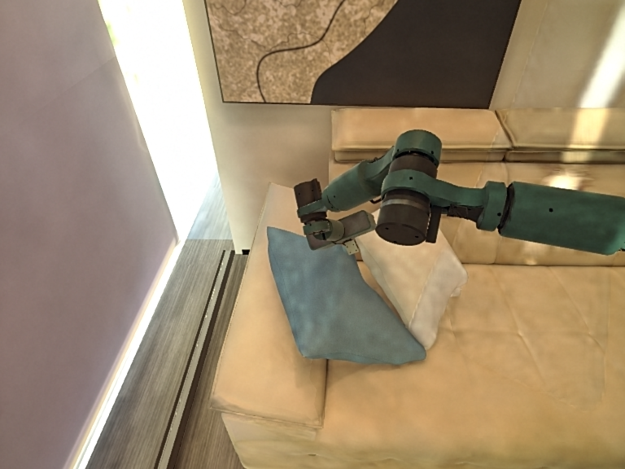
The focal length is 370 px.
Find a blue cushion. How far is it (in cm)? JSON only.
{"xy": [321, 309], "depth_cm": 92.0}
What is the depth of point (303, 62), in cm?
130.3
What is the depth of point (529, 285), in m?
1.270
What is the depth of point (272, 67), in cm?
132.0
